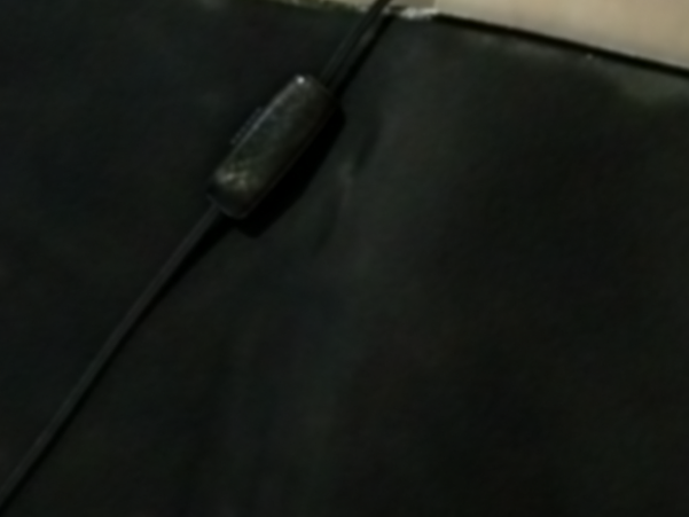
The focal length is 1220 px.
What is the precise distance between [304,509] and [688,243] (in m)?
0.138

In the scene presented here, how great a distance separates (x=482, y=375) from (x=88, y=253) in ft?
0.444

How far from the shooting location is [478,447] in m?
0.370

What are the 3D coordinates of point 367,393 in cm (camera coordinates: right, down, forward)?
(0.7, 4.1, 37.3)

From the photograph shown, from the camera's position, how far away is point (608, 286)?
0.368m

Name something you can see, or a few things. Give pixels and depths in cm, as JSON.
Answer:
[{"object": "black cord switch", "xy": [239, 175], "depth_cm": 38.5}]

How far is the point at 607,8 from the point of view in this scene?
1.221 ft

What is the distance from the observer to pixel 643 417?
1.206 ft

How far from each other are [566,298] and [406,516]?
8.0 centimetres

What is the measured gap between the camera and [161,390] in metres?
0.401

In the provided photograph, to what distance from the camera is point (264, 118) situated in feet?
1.254

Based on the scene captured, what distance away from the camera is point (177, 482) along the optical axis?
1.314 feet

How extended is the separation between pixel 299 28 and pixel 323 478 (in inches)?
5.65

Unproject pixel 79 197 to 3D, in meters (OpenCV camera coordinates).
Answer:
(-0.089, -0.020, 0.404)

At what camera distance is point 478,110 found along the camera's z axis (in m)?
0.369
